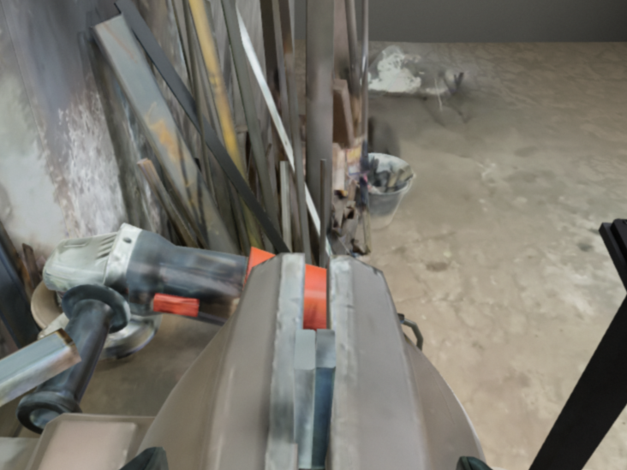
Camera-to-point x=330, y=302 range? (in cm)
25.6 cm
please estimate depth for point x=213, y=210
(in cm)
68.3 cm
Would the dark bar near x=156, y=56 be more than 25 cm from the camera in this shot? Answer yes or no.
yes
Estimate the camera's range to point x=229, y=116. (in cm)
73.3 cm
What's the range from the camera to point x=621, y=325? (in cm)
59.3 cm
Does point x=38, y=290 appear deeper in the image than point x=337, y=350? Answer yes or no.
yes
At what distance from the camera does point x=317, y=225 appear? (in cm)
128.3 cm
